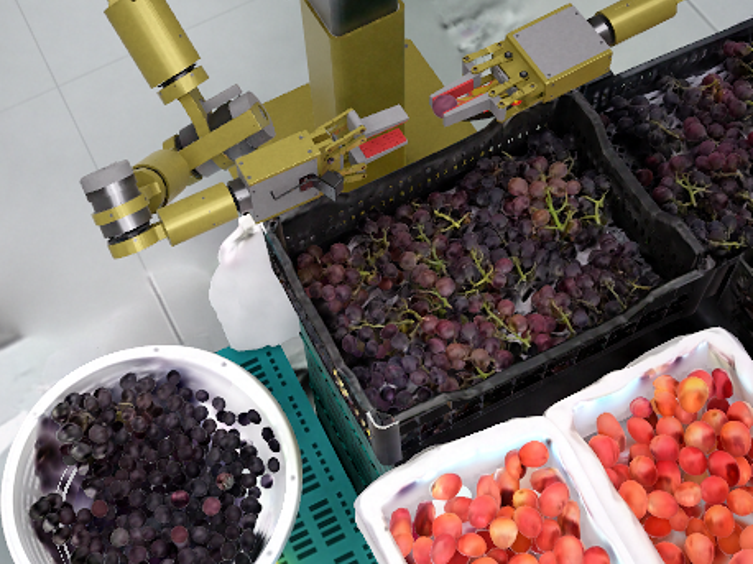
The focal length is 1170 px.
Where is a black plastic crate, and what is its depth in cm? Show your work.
Position in the image: (553, 114)
Endpoints: (315, 349), (641, 185)
Span in the image = √((641 - 315)² + (349 - 185)²) = 365 px
True span ≈ 54.6 cm
Depth = focal length · true span / span in the image = 1170 · 54.6 / 365 = 175.0 cm
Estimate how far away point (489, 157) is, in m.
1.888
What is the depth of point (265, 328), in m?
2.065
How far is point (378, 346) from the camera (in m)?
1.737
